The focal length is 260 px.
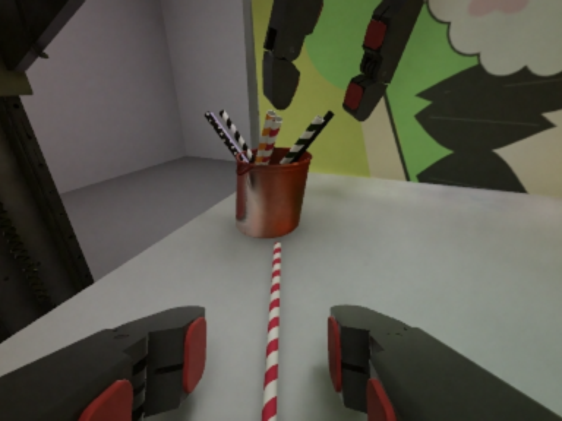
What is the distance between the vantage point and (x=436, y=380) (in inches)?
2.92

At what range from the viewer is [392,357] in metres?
0.090

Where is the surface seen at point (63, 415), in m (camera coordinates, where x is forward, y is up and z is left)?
(0.064, -0.050, 0.053)

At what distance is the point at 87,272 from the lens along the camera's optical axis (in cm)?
46.3

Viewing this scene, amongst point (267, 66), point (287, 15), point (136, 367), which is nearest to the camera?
point (136, 367)

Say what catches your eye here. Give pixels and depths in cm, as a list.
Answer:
- orange striped straw (268, 123): 25.1 cm
- red container (259, 203): 32.5 cm
- dark green striped straw (315, 123): 27.1 cm
- black dotted straw (226, 141): 35.2 cm

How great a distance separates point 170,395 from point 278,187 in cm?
22.9

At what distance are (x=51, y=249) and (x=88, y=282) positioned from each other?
81 mm

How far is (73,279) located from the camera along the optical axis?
1.538ft

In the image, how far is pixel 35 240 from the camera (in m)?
0.417

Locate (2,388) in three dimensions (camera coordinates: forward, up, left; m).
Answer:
(0.074, -0.050, 0.079)

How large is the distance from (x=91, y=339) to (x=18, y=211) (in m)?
0.424

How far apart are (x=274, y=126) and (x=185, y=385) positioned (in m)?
0.212

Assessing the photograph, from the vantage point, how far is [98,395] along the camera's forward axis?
0.075m

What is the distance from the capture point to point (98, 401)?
73 millimetres

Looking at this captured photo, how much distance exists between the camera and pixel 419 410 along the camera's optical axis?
0.202 feet

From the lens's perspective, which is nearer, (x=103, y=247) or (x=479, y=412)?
(x=479, y=412)

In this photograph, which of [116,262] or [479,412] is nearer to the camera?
[479,412]
